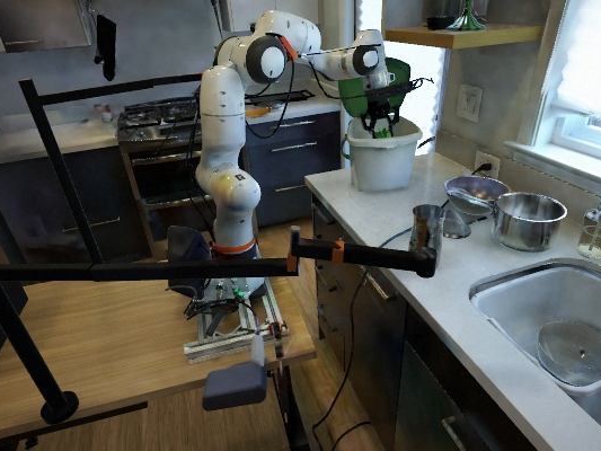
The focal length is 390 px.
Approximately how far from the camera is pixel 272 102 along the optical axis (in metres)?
2.77

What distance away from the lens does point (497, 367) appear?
74.7 cm

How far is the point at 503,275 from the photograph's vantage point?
3.285 ft

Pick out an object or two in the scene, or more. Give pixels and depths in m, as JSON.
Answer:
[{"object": "small black dish", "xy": [442, 24], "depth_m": 1.223}, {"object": "grey bowl", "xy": [582, 359], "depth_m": 1.004}, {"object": "steel pot", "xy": [544, 229], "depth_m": 1.012}]

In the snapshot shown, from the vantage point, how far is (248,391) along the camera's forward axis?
94.0cm

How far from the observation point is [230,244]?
1.10 meters

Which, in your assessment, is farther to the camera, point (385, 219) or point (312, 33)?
point (385, 219)

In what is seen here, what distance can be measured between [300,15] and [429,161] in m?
1.61

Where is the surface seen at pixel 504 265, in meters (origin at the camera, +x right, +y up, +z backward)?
(0.534, -0.105, -1.018)

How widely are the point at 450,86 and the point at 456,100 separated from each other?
6.9 cm

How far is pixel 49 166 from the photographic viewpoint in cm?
226.3

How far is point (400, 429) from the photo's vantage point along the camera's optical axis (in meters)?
1.23

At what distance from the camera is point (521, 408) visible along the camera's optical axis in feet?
2.20

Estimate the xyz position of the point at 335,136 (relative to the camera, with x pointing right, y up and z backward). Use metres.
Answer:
(0.253, 0.641, -2.816)

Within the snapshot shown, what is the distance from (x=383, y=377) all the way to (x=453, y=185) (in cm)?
68.7

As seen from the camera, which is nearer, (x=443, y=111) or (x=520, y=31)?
(x=520, y=31)

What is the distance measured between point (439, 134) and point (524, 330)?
3.135 feet
